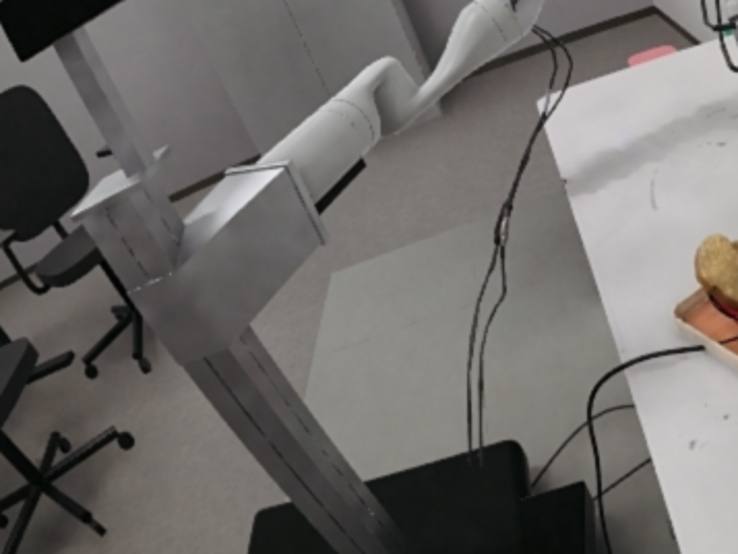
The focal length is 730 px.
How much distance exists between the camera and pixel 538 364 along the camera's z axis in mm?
1689

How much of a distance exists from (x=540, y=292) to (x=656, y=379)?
3.814 feet

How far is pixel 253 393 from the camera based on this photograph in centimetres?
93.7

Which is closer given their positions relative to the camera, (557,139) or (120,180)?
(120,180)

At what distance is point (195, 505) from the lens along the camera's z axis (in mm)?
1867

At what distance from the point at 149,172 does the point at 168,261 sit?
0.350 ft

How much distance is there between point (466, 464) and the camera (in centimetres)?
137.5

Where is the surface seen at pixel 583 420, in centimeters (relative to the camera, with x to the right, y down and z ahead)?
(45.2, 31.0, 147.6)

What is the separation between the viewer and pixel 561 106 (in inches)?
59.75

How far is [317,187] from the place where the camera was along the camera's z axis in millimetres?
923

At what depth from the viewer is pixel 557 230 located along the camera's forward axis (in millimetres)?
2132

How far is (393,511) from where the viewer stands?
136.3cm

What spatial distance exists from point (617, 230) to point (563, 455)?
1.929 ft

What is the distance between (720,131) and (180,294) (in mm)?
921

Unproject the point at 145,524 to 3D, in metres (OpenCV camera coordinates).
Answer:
(-0.647, 0.673, 1.900)

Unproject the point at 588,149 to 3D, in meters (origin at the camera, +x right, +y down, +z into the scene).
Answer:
(0.404, -0.240, 1.294)

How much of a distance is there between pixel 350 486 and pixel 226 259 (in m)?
0.425

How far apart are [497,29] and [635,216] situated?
0.357 m

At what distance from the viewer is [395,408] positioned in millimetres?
1811
